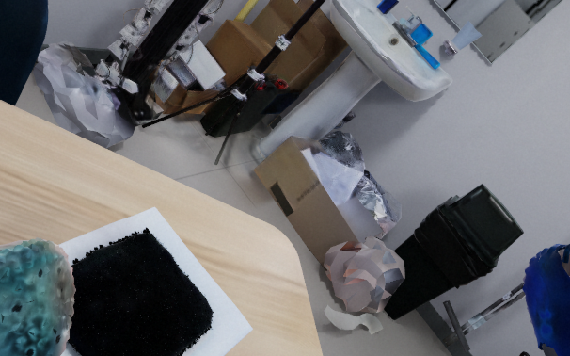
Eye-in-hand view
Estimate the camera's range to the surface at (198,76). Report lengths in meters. 2.02
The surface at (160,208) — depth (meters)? 0.53
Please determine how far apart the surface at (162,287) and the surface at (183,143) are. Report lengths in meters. 1.72
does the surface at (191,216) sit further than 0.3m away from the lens Yes.
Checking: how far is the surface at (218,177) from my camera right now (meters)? 2.04
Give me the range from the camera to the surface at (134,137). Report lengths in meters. 1.85
